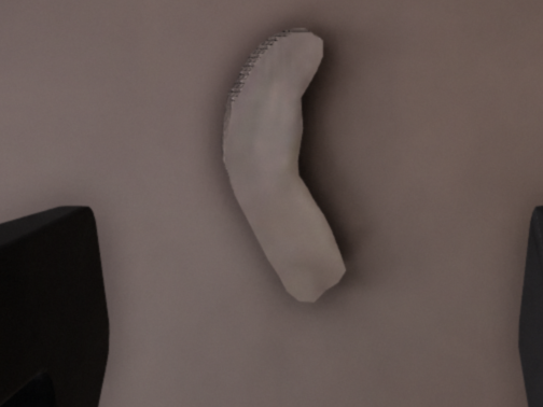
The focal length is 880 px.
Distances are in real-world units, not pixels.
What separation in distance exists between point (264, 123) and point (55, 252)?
0.04 metres

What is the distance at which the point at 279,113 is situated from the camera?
0.307 ft

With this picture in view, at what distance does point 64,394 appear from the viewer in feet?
0.22

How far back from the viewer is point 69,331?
68 millimetres

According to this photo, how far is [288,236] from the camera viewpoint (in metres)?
0.10

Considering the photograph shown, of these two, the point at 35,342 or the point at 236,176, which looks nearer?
the point at 35,342

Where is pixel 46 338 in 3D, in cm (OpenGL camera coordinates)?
(-1.5, -0.9, -6.3)

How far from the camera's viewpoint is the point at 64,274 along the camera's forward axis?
0.217 ft

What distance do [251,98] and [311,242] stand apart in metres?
0.02

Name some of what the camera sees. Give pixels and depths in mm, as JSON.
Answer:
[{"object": "cabbage shred", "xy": [249, 115], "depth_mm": 93}]

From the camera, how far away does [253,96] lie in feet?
0.30

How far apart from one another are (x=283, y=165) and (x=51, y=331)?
3.8cm

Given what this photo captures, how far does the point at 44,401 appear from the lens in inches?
2.56

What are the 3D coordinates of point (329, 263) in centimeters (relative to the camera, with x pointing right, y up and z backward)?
(0.6, -0.7, -9.9)

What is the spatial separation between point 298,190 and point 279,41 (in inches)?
0.65

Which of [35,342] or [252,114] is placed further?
[252,114]

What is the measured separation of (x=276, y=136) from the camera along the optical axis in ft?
0.31
